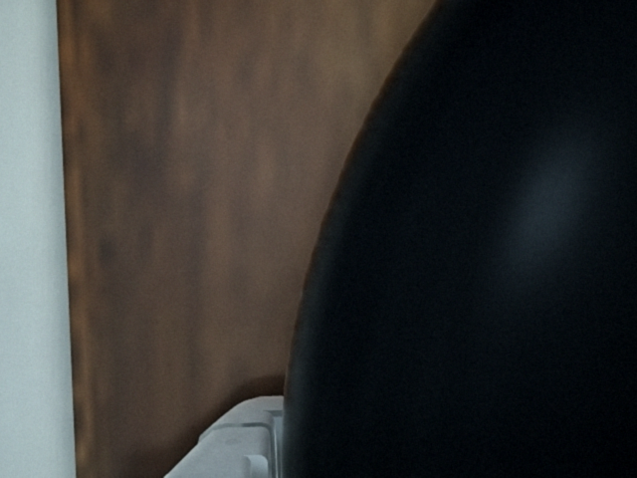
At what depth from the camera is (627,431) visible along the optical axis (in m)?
0.070

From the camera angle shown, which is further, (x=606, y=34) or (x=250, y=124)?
(x=250, y=124)

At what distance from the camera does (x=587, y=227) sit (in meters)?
0.068

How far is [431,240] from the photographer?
0.233 feet

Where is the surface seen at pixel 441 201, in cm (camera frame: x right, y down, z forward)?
(1.1, -0.3, 7.1)

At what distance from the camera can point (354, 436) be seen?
0.075 m

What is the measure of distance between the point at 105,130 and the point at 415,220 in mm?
57

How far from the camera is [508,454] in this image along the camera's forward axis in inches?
2.79

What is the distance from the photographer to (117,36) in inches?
4.37

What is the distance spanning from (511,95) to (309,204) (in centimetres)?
4.8

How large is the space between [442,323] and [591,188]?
17mm

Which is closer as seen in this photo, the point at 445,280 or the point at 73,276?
the point at 445,280

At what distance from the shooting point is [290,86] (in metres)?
0.112

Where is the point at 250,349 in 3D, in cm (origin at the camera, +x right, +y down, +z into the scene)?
(-1.0, 1.6, 11.5)

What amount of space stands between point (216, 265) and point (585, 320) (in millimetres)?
58

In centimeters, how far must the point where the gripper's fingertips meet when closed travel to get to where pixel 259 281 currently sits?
2.8

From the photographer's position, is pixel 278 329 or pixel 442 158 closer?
pixel 442 158

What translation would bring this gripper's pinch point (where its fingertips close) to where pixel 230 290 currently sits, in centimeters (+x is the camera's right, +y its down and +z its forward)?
(-2.3, -1.5, 1.1)

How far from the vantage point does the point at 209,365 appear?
115 millimetres

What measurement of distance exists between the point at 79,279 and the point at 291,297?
0.099 ft

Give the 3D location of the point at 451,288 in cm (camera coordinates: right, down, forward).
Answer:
(1.2, 0.4, 7.1)

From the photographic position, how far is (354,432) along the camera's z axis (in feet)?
0.246

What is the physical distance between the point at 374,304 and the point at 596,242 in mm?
20
